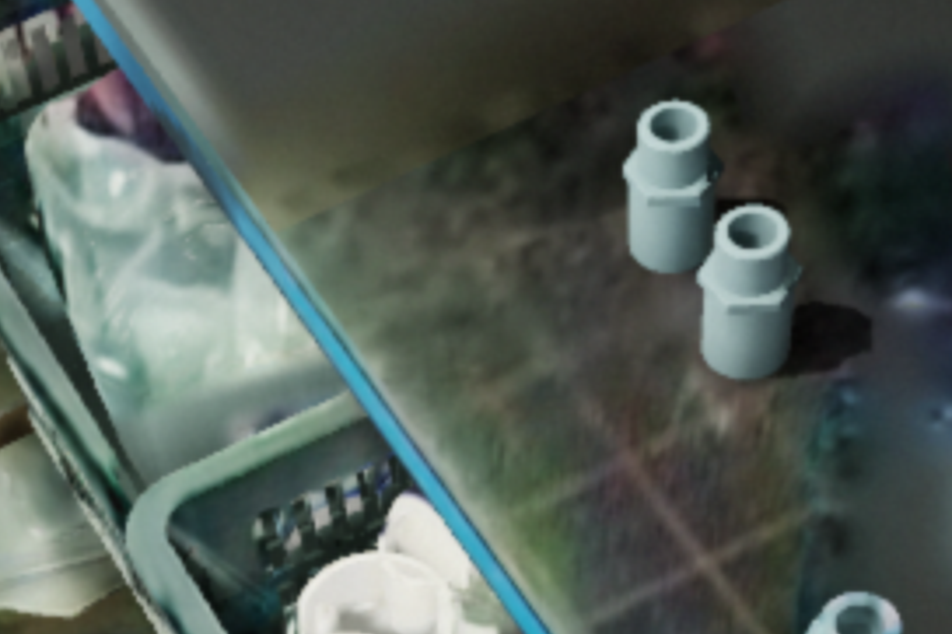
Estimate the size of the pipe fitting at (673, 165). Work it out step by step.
Physical size ~ 6.4 cm
Edges: (673, 102), (673, 272)
Apparent size = 272 - 102 = 170 px
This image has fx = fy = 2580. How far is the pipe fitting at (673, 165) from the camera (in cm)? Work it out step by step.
Distance from the camera = focal length * physical size / apparent size = 2580 * 6.4 / 170 = 97.1 cm
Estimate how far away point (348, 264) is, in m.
0.981
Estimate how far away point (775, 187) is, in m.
0.975
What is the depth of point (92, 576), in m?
1.755
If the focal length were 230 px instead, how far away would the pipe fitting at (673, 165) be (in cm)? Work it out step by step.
Distance from the camera = focal length * physical size / apparent size = 230 * 6.4 / 170 = 8.7 cm
